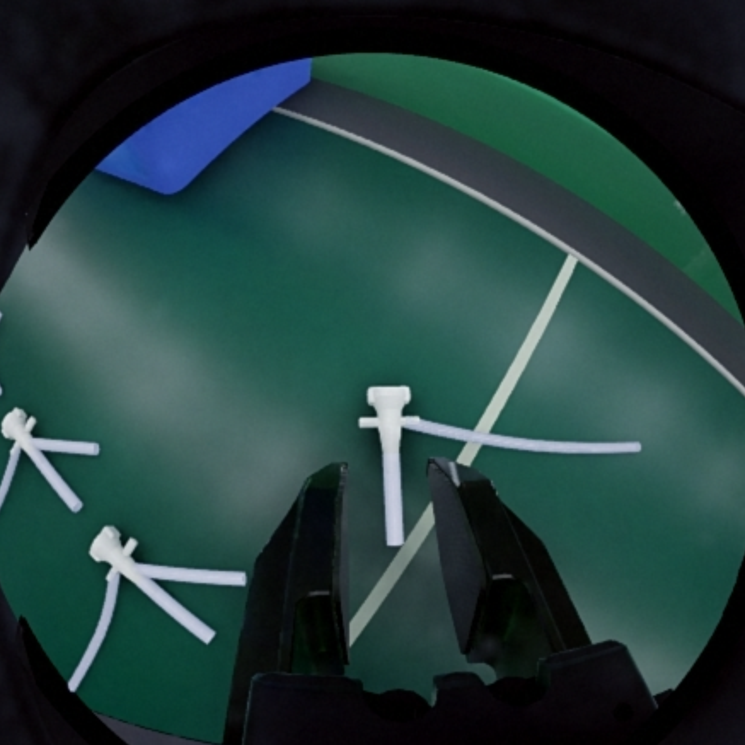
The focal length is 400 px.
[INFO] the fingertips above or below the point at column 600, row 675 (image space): above
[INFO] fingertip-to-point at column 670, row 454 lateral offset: right by 0.115 m
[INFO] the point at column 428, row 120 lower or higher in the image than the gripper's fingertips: higher
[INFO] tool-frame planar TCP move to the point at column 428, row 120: right by 0.030 m / up by 0.125 m
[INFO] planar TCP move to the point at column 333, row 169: left by 0.020 m / up by 0.092 m
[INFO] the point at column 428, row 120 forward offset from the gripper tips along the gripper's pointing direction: 0.133 m
